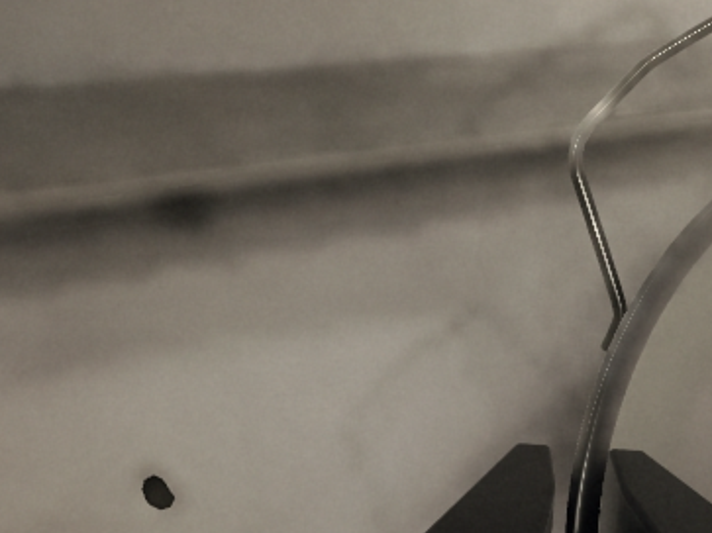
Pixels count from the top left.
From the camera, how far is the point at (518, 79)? I'd estimate 117 mm.
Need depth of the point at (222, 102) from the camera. Somewhere near 105 mm.
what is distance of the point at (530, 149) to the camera 137 mm, roughly.
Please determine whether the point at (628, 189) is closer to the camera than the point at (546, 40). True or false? false
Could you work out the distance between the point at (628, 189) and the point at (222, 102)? That's roughly 70 mm.
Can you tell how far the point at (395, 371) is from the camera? Somewhere near 132 mm.
